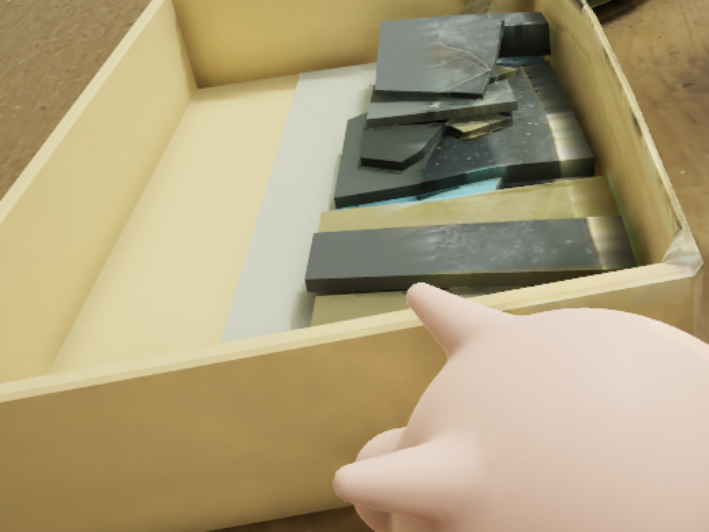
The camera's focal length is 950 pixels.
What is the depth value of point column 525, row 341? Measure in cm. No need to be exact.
11

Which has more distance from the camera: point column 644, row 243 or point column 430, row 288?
point column 644, row 243

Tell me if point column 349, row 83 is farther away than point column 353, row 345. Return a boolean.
True

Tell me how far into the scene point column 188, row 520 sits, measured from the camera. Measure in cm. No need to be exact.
18

